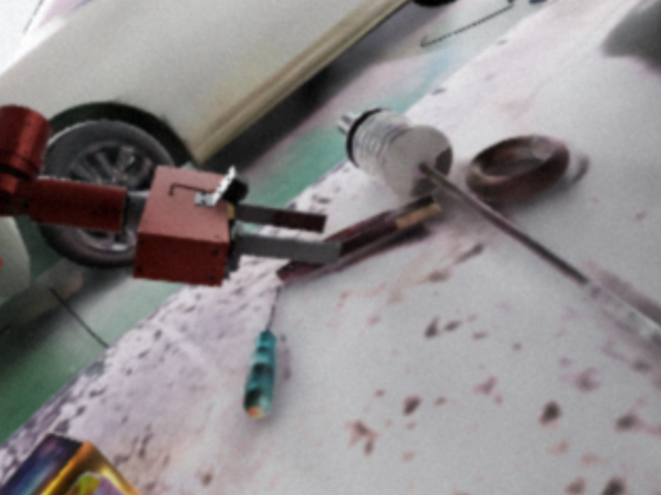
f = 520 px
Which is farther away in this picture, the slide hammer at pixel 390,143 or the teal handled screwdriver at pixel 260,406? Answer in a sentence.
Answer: In this photo, of the slide hammer at pixel 390,143 and the teal handled screwdriver at pixel 260,406, the more distant one is the slide hammer.
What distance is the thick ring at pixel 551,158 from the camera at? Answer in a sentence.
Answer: The thick ring at pixel 551,158 appears at a camera distance of 46.8 centimetres.
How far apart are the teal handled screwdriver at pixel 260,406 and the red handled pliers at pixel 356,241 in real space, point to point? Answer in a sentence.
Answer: The teal handled screwdriver at pixel 260,406 and the red handled pliers at pixel 356,241 sit about 19.6 centimetres from each other.
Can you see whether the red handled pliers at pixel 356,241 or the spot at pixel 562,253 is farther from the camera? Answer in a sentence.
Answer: Comparing the red handled pliers at pixel 356,241 with the spot at pixel 562,253, the object at greater depth is the red handled pliers at pixel 356,241.
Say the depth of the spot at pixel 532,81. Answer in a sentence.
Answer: From the lens, the spot at pixel 532,81 is about 66.6 centimetres away.
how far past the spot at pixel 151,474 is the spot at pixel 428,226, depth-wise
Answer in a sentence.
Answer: The spot at pixel 428,226 is more remote from the camera than the spot at pixel 151,474 by 11.7 centimetres.
